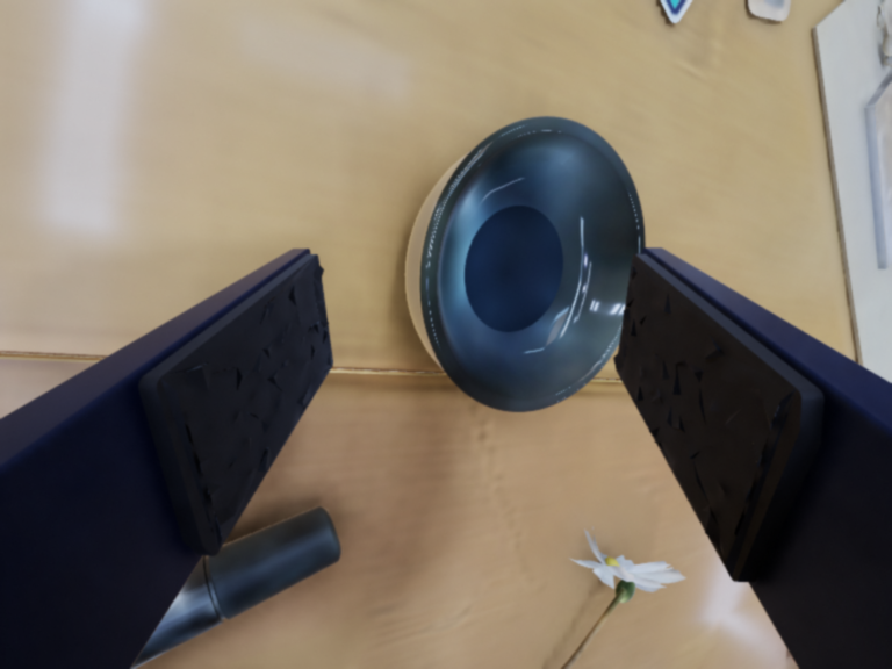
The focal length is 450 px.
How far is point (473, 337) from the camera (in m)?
0.154
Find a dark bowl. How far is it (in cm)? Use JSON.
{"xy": [539, 217], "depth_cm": 16.0}
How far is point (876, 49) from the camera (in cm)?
27.4
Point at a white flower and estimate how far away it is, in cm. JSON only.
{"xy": [605, 572], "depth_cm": 22.9}
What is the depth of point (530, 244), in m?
0.161
